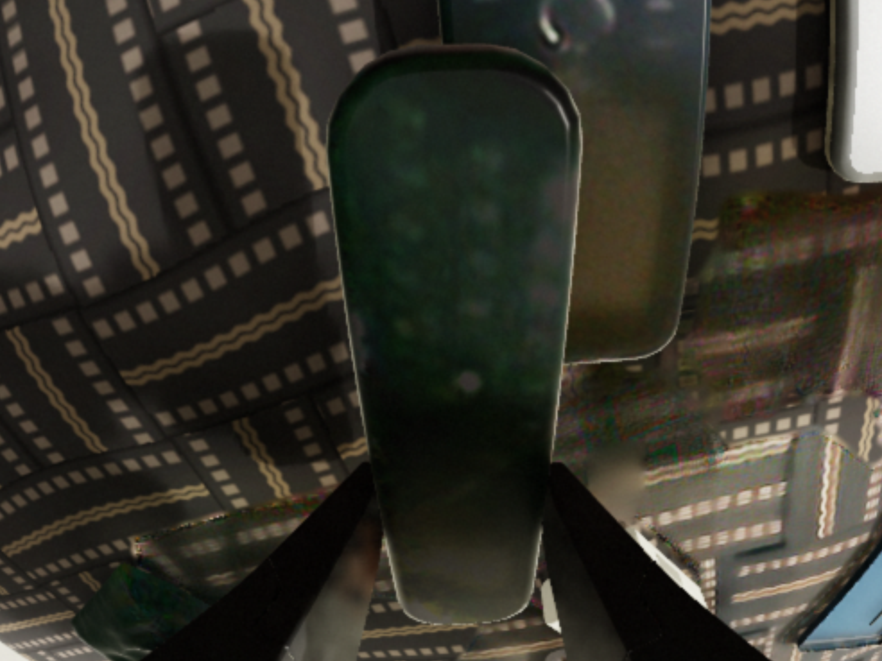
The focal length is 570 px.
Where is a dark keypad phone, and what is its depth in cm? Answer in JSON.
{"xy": [434, 169], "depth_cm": 6.9}
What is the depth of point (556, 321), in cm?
8.2
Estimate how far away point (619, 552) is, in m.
0.080
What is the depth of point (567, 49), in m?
0.105
